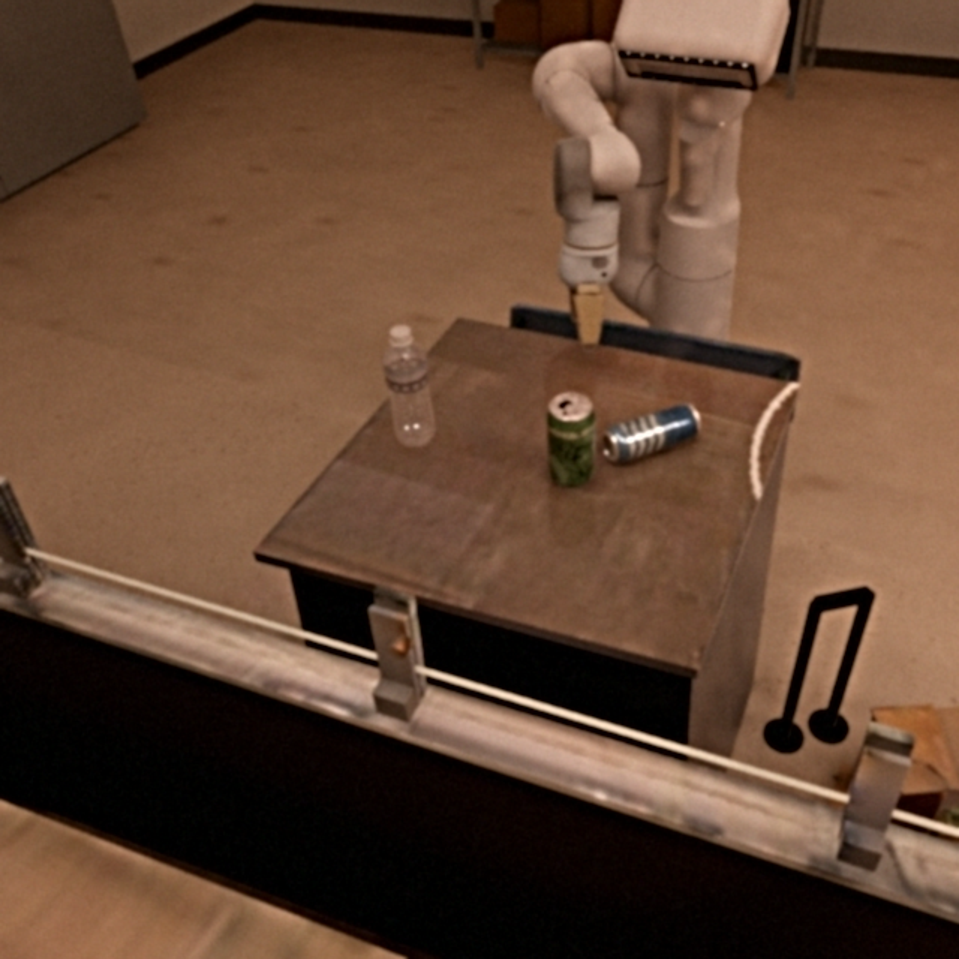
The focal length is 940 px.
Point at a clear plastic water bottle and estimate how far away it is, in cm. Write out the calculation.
Pixel: (414, 421)
Endpoints: (389, 394), (428, 389)
Apparent size = √((428 − 389)² + (394 − 389)²) = 39 px
True size ≈ 5.5 cm
Depth = focal length × true size / apparent size = 940 × 5.5 / 39 = 132.6 cm
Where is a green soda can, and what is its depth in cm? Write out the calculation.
Pixel: (565, 438)
Endpoints: (570, 394), (570, 488)
Apparent size = 488 − 394 = 94 px
True size ≈ 13.1 cm
Depth = focal length × true size / apparent size = 940 × 13.1 / 94 = 131.0 cm
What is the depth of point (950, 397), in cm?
266.8
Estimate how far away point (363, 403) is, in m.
2.851
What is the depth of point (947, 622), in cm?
209.2
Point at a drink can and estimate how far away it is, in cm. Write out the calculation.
Pixel: (634, 438)
Endpoints: (604, 448), (697, 418)
Apparent size = √((697 − 604)² + (448 − 418)²) = 98 px
True size ≈ 13.9 cm
Depth = focal length × true size / apparent size = 940 × 13.9 / 98 = 133.3 cm
